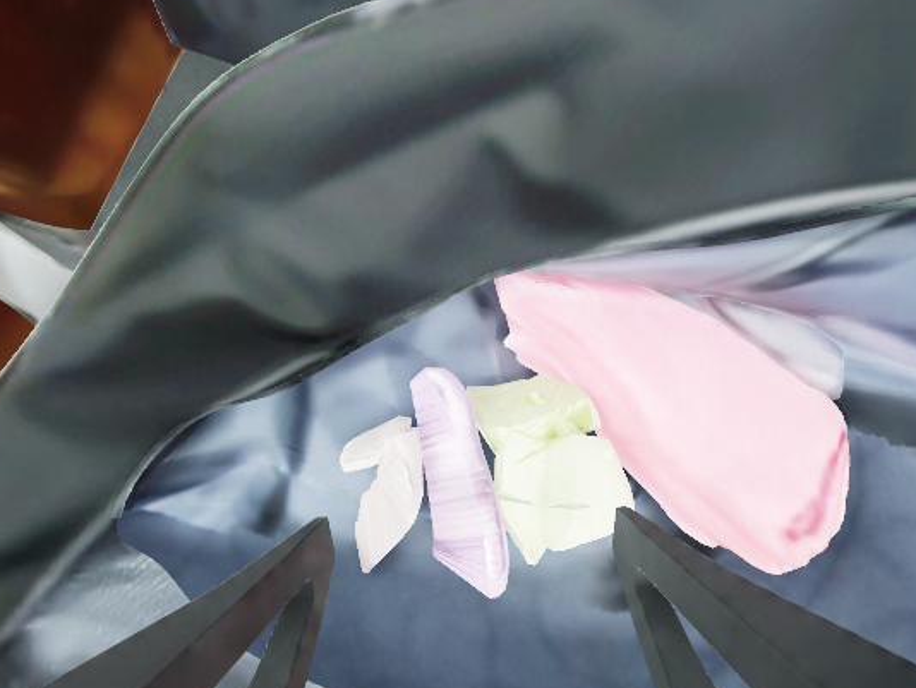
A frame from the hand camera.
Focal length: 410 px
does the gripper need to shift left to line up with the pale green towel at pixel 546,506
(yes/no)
No
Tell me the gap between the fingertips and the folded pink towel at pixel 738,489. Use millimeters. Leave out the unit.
163
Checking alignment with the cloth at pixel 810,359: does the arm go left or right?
right
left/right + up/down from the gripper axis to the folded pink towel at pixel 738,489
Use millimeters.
right by 132, down by 51
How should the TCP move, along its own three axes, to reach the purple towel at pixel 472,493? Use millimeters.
right by 2, down by 62, forward by 92
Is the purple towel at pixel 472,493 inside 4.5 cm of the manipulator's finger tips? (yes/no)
No
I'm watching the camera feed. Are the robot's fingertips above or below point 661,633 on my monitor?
Above
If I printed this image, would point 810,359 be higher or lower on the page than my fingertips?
Higher
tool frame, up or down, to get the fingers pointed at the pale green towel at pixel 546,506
down
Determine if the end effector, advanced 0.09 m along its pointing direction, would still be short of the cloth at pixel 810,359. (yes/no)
Yes
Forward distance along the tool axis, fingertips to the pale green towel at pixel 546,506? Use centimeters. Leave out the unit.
9.0
